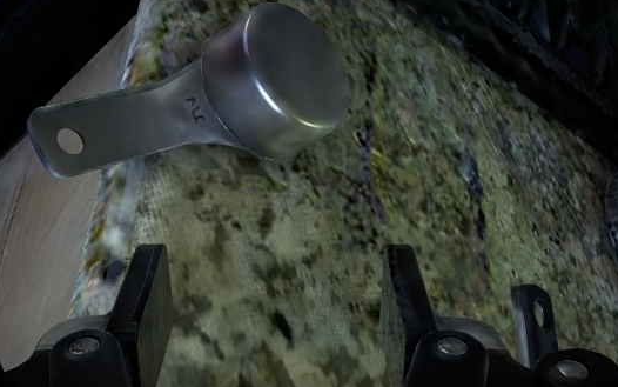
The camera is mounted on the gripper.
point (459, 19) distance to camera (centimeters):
41.3
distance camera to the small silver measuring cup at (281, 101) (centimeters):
25.5
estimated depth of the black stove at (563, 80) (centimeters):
45.7
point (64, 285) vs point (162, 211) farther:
point (64, 285)
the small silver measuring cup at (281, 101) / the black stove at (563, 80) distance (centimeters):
26.5
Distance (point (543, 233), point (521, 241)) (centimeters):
2.7
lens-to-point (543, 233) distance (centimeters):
41.3
